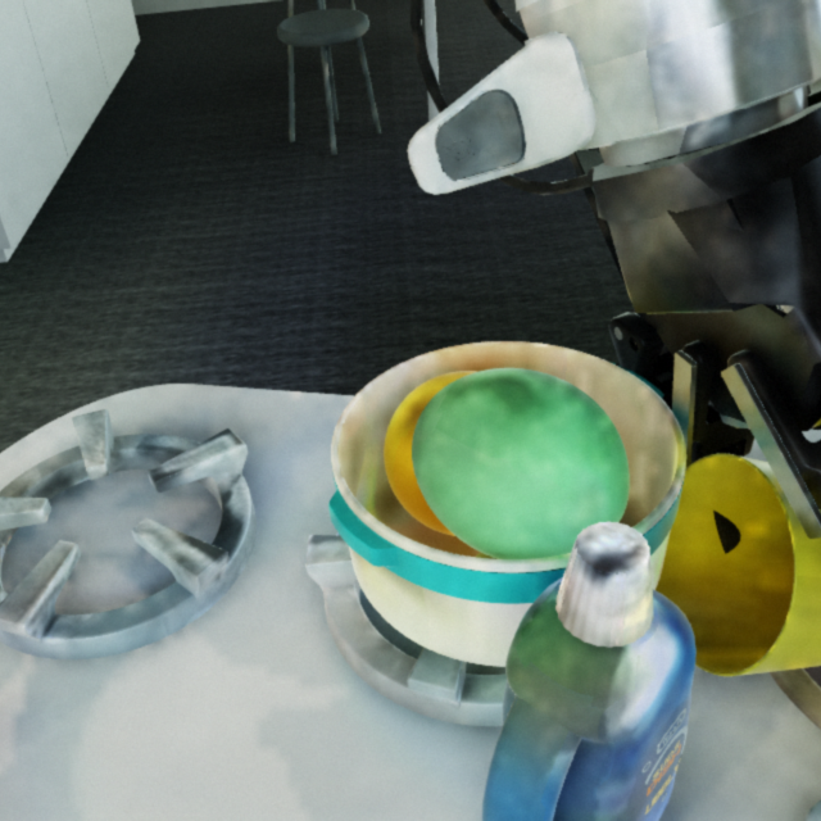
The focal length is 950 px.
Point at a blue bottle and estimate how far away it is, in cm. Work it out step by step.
Position in the image: (602, 742)
Opposite edges: (504, 696), (688, 720)
Apparent size = sqrt((688 - 504)**2 + (720 - 696)**2) = 186 px
Real size ~ 5.2 cm
Depth = focal length * real size / apparent size = 950 * 5.2 / 186 = 26.6 cm
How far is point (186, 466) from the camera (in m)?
0.436
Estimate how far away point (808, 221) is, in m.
0.271
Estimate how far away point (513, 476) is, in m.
0.279
